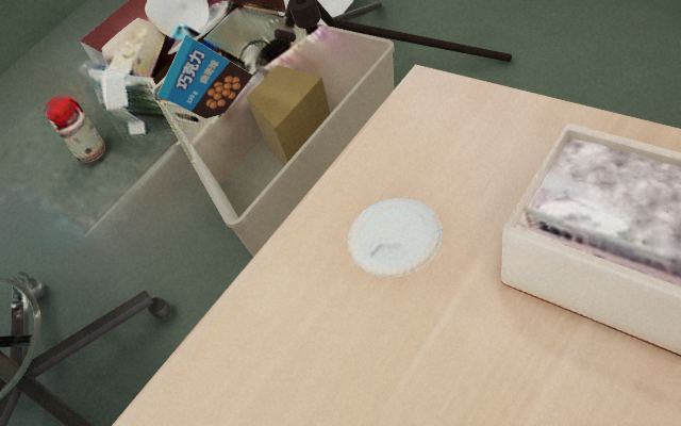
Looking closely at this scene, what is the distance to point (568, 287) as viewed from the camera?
0.497m

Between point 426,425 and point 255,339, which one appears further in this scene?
point 255,339

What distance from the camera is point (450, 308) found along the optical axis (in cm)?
53.0

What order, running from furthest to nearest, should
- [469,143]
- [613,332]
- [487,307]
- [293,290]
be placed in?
1. [469,143]
2. [293,290]
3. [487,307]
4. [613,332]

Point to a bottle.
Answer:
(66, 125)

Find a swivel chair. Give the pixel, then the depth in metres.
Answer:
[13,366], 1.375 metres

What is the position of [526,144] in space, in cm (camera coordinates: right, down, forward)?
(15.5, -5.7, 60.9)

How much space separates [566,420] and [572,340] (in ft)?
0.186

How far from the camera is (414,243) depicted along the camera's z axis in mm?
569

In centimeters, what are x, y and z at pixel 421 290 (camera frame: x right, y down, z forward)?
(6.1, 5.7, 54.4)

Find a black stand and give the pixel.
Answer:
(297, 10)

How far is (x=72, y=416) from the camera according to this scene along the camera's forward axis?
1336mm

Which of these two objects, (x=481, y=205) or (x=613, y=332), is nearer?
(x=613, y=332)

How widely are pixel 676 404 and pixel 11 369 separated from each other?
124.5 cm

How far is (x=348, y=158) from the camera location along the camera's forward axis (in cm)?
64.4

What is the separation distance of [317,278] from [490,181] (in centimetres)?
16.0

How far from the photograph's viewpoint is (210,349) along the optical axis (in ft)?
1.815

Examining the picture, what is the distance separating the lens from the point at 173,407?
0.530 meters

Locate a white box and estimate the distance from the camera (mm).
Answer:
[634, 292], 468 mm

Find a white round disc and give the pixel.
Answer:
[393, 246]

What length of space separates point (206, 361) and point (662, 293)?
0.320 metres

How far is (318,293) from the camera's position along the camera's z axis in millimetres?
563
